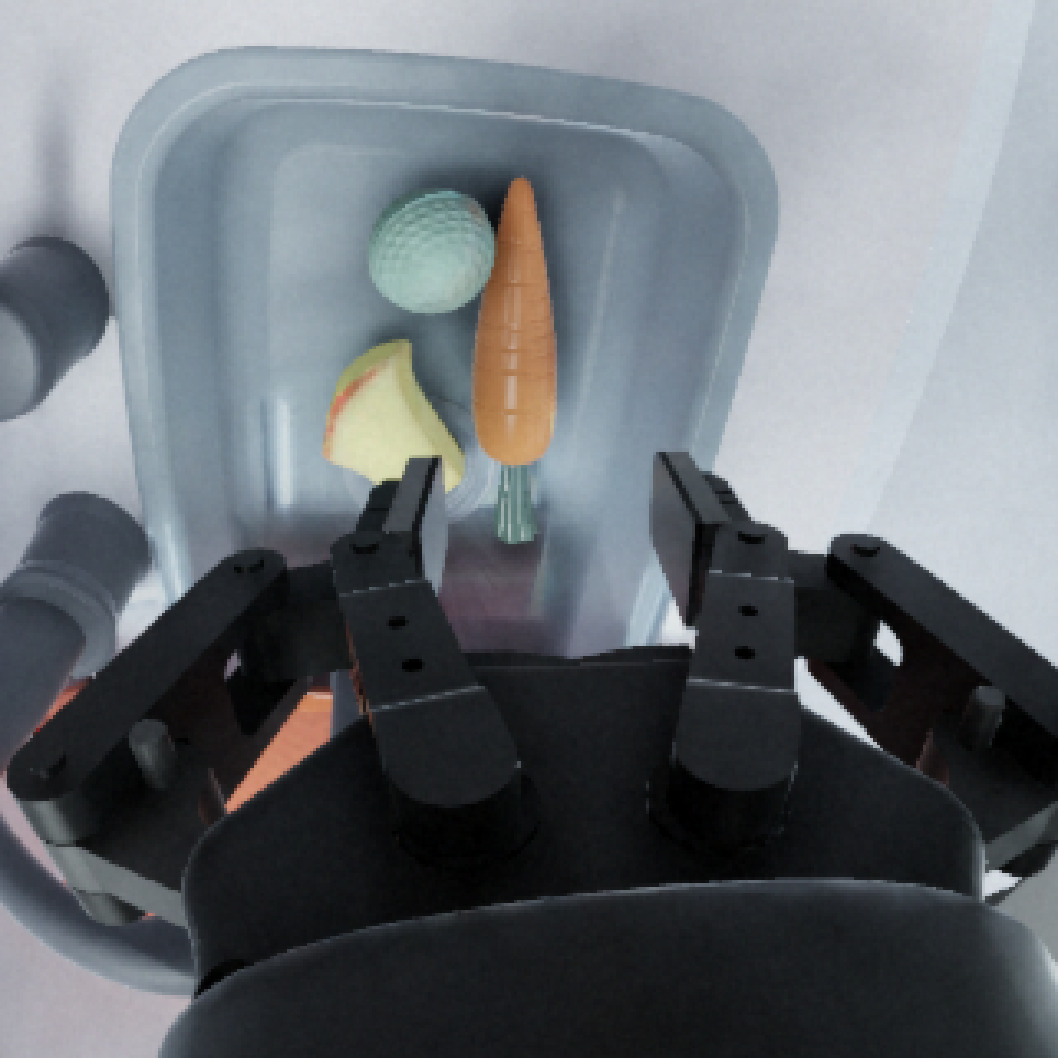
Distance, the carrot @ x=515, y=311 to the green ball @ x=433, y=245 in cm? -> 4.0
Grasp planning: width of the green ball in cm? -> 3.8
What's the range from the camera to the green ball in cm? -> 20.5
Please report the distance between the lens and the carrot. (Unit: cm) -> 23.5
